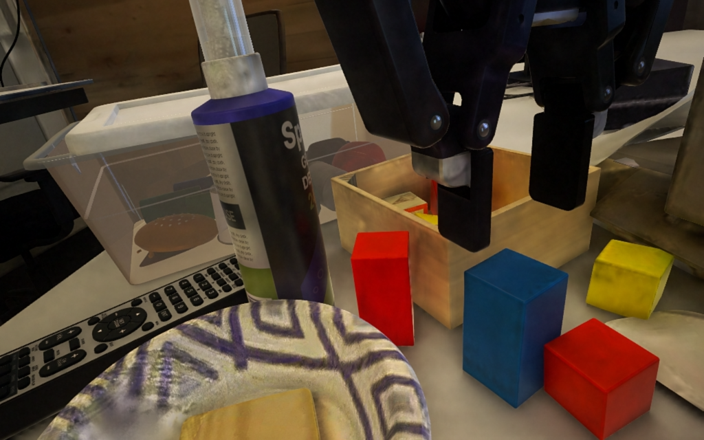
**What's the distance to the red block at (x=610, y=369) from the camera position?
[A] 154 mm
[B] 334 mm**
A

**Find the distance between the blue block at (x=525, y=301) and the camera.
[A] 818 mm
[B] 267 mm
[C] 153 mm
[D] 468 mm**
C

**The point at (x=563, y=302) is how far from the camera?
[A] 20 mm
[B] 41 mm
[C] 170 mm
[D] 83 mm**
C

